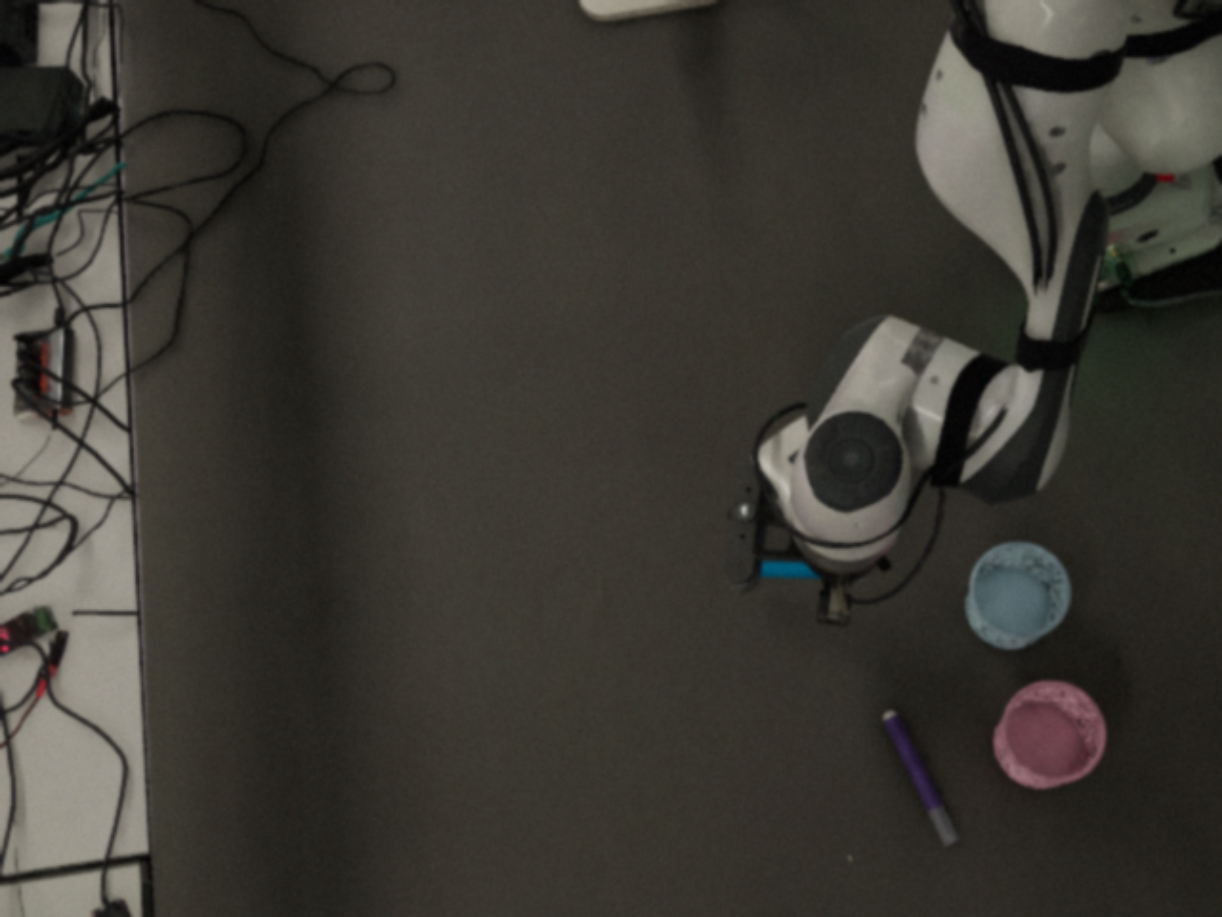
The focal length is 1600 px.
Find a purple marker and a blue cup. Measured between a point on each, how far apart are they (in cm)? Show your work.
Purple marker: at (928, 793), depth ≈ 148.5 cm
Blue cup: at (1014, 604), depth ≈ 153.6 cm
Offset in the image plane ≈ 19.5 cm
Depth offset = 153.6 - 148.5 = 5.1 cm
Total distance = sqrt(offset in the image plane^2 + depth offset^2) = sqrt(19.5^2 + 5.1^2) = 20.2 cm
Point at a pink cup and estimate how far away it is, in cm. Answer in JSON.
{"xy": [1051, 744], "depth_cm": 149.6}
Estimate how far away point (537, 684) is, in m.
1.57
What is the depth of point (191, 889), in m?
1.56
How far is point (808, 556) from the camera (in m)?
1.27
